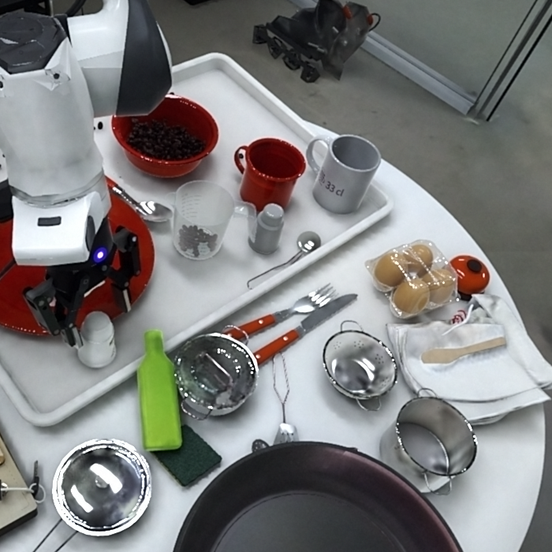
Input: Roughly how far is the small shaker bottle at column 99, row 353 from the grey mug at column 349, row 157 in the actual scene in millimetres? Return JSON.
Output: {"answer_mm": 512}
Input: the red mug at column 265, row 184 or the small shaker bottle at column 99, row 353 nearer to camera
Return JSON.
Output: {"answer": "small shaker bottle"}
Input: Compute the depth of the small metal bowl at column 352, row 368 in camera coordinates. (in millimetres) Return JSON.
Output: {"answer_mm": 836}
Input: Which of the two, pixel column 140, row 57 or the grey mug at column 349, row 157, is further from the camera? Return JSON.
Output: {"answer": "grey mug at column 349, row 157"}
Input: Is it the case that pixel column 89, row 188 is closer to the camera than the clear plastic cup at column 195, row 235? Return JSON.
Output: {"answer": true}
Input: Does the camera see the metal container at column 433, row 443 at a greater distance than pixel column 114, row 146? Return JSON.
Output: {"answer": false}
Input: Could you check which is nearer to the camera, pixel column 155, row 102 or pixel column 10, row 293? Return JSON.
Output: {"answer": "pixel column 155, row 102"}
